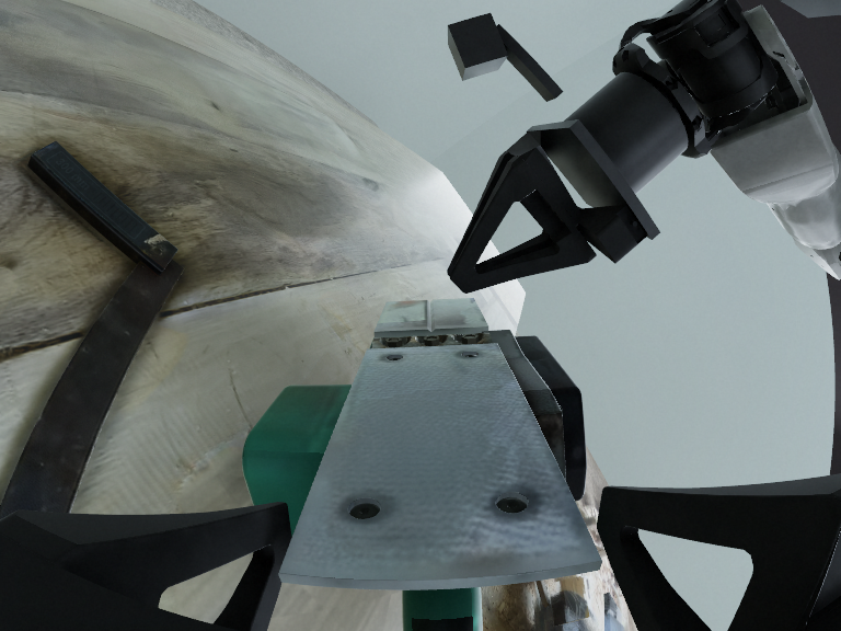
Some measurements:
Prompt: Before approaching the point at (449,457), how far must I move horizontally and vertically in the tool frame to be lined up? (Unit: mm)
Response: 2 millimeters right / 12 millimeters up

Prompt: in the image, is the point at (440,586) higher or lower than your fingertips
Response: lower

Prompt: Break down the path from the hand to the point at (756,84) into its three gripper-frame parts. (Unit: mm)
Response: 176 millimeters right / 182 millimeters up / 47 millimeters forward

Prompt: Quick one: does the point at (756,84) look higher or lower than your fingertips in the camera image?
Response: higher

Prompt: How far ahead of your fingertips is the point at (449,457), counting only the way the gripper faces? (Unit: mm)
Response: around 21 millimeters

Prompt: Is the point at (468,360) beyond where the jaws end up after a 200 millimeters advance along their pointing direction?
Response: no

